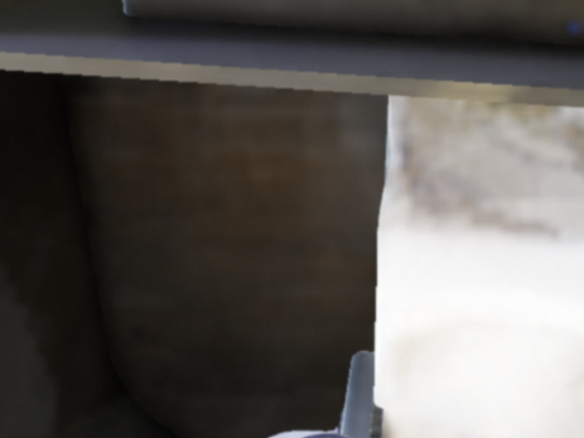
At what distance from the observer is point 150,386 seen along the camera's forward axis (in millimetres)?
304

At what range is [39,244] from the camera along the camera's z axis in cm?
24.1

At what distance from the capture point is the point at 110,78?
0.250 meters

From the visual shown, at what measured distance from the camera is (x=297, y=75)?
0.094m

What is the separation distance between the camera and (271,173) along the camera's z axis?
256 mm

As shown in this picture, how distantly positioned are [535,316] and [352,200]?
0.147 m

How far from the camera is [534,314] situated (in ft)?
0.364

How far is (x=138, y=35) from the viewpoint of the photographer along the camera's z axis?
0.342ft

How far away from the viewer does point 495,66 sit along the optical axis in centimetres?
9.6

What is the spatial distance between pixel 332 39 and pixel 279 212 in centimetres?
15.9

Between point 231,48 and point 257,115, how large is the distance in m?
0.148

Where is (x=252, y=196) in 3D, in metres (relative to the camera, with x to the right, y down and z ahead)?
(-0.011, -0.006, 0.261)

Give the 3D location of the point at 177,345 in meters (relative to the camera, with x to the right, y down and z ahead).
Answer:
(-0.039, 0.044, 0.293)

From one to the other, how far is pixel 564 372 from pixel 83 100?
0.586 ft

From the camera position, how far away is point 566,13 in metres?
0.102

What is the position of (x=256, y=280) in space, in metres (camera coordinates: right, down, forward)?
(-0.011, 0.020, 0.275)
